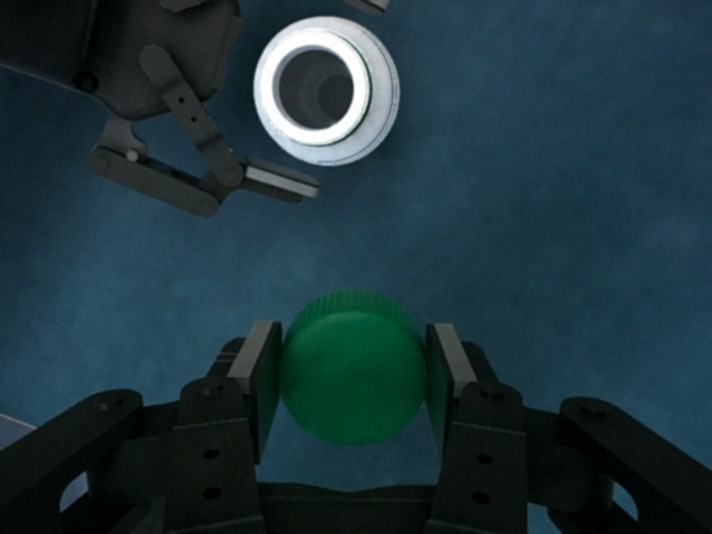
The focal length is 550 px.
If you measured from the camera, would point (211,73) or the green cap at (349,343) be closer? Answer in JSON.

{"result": "green cap at (349,343)"}

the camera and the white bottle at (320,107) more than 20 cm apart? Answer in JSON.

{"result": true}

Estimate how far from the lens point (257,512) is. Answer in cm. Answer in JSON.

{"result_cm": 7.0}

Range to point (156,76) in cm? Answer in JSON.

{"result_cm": 22.4}

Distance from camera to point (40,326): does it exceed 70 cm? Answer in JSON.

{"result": false}

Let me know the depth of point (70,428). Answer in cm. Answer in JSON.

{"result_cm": 9.7}

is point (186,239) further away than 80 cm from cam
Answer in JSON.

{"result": false}

